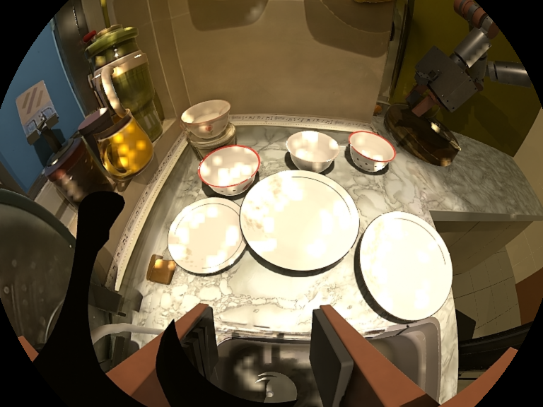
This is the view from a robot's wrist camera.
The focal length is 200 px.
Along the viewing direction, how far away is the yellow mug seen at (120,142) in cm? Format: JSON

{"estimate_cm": 22.1}

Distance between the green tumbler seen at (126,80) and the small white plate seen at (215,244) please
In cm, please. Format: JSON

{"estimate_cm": 31.8}

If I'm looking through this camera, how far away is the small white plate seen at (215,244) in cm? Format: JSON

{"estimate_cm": 32.3}

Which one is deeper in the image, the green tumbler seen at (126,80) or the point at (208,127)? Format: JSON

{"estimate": "point at (208,127)"}

